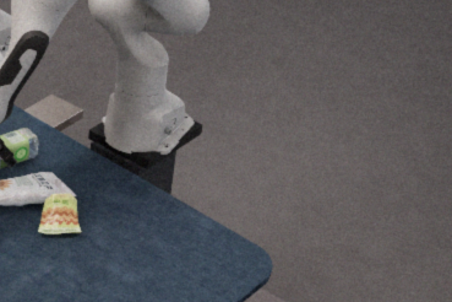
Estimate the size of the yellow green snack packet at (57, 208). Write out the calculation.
True span ≈ 8.5 cm
Edge pixels: (56, 194), (59, 233)
Span in the image = sqrt((59 - 56)^2 + (233 - 194)^2) = 39 px
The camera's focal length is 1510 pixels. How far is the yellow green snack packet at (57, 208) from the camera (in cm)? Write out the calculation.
Depth = focal length * true span / span in the image = 1510 * 8.5 / 39 = 329.1 cm
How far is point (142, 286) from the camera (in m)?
3.03
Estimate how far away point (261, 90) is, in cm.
506.3
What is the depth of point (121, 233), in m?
3.16
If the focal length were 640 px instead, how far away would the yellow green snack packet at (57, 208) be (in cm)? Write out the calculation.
Depth = focal length * true span / span in the image = 640 * 8.5 / 39 = 139.5 cm
